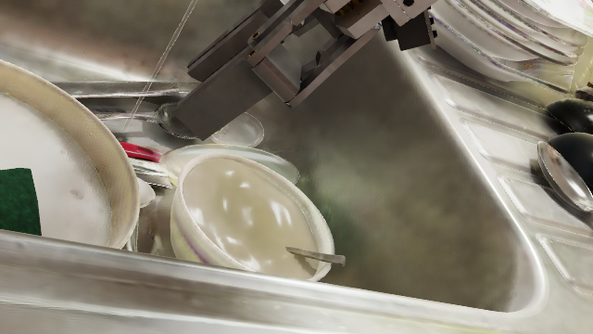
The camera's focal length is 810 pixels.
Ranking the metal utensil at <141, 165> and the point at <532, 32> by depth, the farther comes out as the point at <532, 32>.
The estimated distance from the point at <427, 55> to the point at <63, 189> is 30.4 cm.
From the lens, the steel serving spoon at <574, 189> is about 55.6 cm away.
